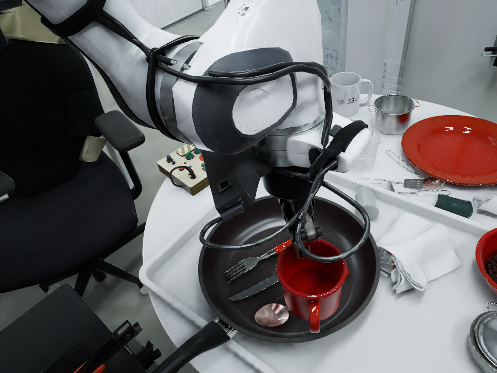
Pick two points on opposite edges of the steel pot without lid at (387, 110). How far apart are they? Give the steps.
Actual size: about 10.1 cm
Edges: (373, 103), (410, 122)
Apparent size = sqrt((410 - 373)^2 + (122 - 103)^2) = 42 px
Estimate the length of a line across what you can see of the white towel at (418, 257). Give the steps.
Actual size: about 12.8 cm
Edges: (394, 222), (433, 279)
Apparent size = sqrt((433 - 394)^2 + (279 - 222)^2) = 69 px
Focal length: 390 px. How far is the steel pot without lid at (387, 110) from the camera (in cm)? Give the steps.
Distance = focal length * actual size / apparent size = 390 * 10.1 / 42 = 93.8 cm
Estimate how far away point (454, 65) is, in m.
1.678
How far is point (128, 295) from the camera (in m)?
1.599
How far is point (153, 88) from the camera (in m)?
0.331
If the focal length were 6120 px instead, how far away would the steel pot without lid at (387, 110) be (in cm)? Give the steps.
Distance = focal length * actual size / apparent size = 6120 * 10.1 / 42 = 1471.7 cm
